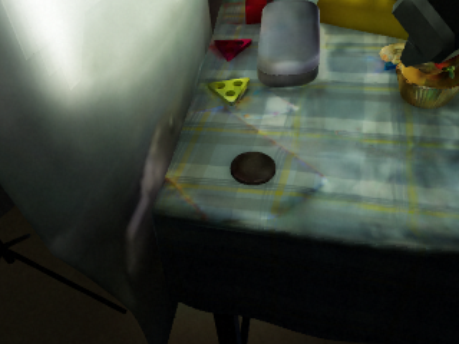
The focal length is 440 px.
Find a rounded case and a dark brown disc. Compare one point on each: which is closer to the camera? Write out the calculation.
Rounded case: pixel (281, 27), depth ≈ 56.3 cm
Dark brown disc: pixel (244, 169), depth ≈ 44.6 cm
Depths: 44.6 < 56.3
Closer: dark brown disc
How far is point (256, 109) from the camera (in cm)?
51.6
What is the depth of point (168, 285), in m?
0.527
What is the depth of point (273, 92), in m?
0.534
